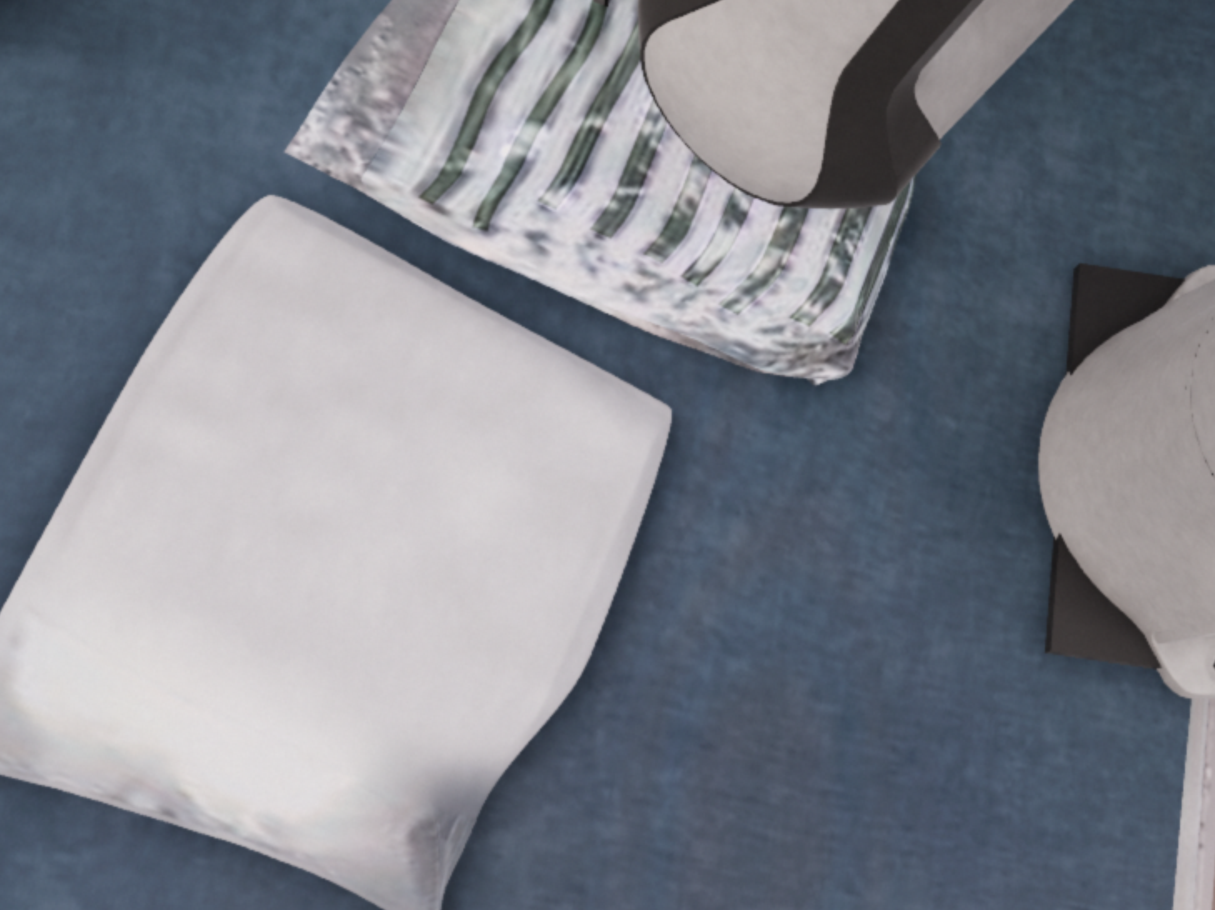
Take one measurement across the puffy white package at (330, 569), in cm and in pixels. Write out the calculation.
Real span ≈ 23.8 cm
Edges: (188, 828), (478, 302)
Span in the image = √((478 - 188)² + (828 - 302)²) = 601 px
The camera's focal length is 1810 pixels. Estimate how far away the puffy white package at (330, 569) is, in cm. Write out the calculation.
Distance = focal length × real span / span in the image = 1810 × 23.8 / 601 = 71.7 cm
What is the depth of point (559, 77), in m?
0.793
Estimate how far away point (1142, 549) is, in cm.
71.7
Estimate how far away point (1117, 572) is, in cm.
74.2
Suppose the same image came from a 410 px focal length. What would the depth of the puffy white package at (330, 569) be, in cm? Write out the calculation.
Distance = focal length × real span / span in the image = 410 × 23.8 / 601 = 16.2 cm
